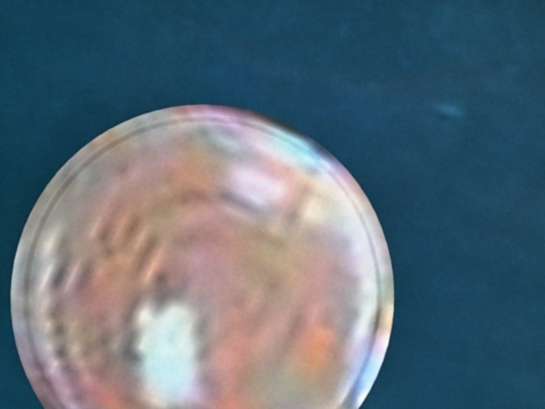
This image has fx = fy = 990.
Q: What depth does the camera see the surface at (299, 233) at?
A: The camera is 232 millimeters from the surface at (299, 233).
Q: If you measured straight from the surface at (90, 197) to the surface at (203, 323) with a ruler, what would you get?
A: I'd say 40 millimeters.
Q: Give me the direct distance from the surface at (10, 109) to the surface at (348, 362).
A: approx 142 millimeters
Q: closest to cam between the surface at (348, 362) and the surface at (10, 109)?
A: It's the surface at (348, 362).
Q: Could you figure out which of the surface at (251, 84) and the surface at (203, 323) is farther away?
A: My answer is the surface at (251, 84).
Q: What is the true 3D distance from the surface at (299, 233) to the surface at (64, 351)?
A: Estimated: 61 millimeters.
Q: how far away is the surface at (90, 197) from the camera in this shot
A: That's 234 millimeters.
